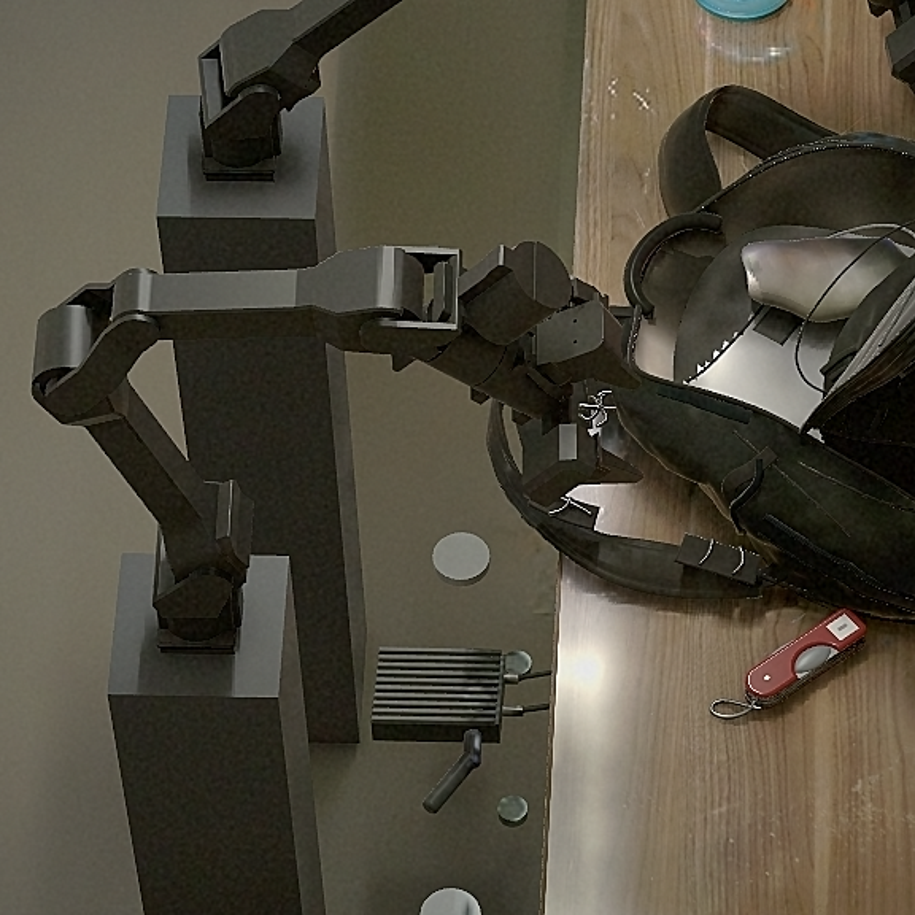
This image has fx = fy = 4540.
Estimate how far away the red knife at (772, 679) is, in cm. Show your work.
Real size ≈ 14.3 cm
Edge pixels: (716, 717), (860, 621)
Apparent size = √((860 − 716)² + (717 − 621)²) = 173 px
Depth = focal length × real size / apparent size = 4540 × 14.3 / 173 = 375.3 cm
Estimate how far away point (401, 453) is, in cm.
490.7
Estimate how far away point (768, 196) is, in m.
3.904
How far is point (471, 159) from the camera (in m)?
5.145
